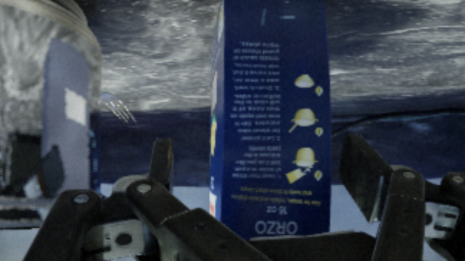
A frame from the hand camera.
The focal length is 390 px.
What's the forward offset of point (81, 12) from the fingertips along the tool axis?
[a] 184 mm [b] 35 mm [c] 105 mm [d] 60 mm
b
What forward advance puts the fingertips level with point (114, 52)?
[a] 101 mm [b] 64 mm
a
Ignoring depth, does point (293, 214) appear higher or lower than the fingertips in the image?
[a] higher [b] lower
b
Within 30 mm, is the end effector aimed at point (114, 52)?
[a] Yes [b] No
b
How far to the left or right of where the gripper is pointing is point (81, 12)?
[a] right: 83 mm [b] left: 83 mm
b
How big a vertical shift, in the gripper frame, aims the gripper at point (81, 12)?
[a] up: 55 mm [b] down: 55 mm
a
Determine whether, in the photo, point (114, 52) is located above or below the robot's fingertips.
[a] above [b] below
a
